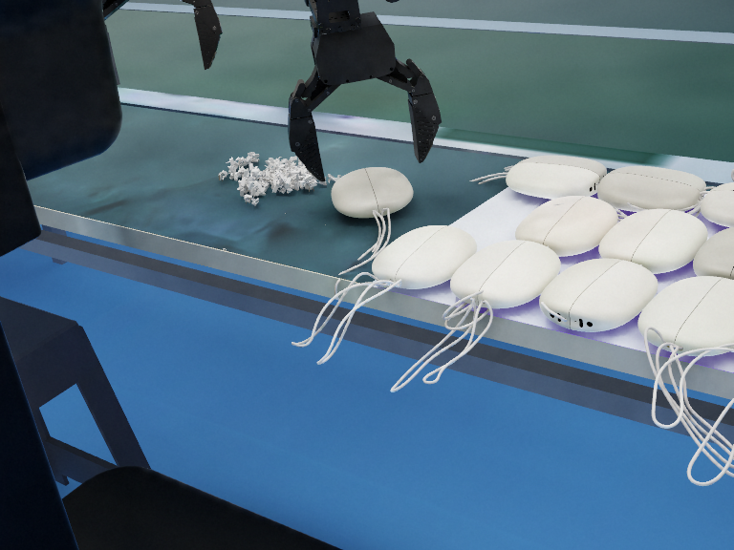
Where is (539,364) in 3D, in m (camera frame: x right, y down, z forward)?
(0.279, 0.144, 1.708)

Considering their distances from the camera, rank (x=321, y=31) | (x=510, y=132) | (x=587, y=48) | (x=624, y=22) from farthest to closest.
(x=624, y=22) → (x=587, y=48) → (x=510, y=132) → (x=321, y=31)

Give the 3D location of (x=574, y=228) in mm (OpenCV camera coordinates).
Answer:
(195, -44, 993)

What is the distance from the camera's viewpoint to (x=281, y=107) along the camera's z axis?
1504mm

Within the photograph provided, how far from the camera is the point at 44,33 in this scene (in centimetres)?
86.1

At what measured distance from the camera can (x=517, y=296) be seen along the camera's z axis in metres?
0.910

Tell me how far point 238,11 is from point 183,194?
89.4 cm

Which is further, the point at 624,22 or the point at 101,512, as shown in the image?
the point at 624,22

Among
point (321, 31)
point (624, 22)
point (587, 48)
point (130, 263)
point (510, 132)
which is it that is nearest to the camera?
point (321, 31)

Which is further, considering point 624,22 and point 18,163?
point 624,22

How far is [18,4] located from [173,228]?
0.401 metres

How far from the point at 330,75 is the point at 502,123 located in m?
0.331

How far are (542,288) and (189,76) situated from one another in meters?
0.963

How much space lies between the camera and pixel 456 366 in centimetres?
179.1

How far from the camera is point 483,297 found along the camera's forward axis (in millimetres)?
917

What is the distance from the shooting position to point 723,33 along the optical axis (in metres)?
1.524

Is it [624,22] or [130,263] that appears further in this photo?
[130,263]

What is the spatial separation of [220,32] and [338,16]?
281 millimetres

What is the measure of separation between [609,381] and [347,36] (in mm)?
812

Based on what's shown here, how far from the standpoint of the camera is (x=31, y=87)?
0.860m

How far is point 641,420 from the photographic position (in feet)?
5.249

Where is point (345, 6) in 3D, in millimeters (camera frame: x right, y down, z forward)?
(-21, -259, 1020)

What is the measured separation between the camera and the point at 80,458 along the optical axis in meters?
1.864
